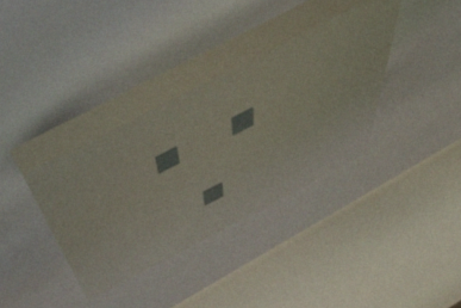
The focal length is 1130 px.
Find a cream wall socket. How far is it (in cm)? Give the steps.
Position in the image: (274, 81)
Edge pixels: (48, 225), (389, 53)
Size in the image = sqrt((389 - 48)^2 + (225 - 53)^2) = 382 px
True size: about 7.8 cm
Depth = focal length * true size / size in the image = 1130 * 7.8 / 382 = 23.1 cm
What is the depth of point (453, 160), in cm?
19.8
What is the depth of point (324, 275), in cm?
18.8
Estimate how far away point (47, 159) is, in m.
0.20
